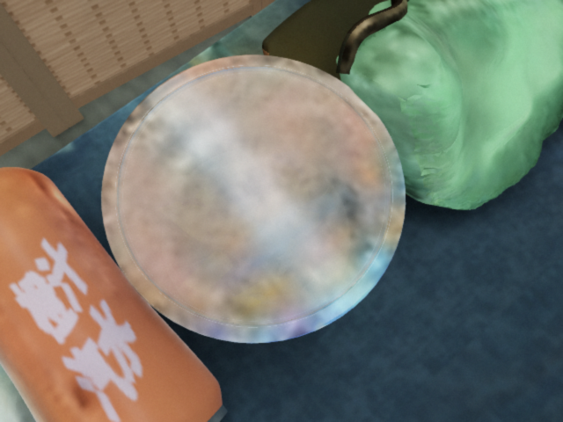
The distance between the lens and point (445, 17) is 183 millimeters.
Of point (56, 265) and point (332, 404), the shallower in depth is point (56, 265).
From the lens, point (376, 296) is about 210 millimeters away.
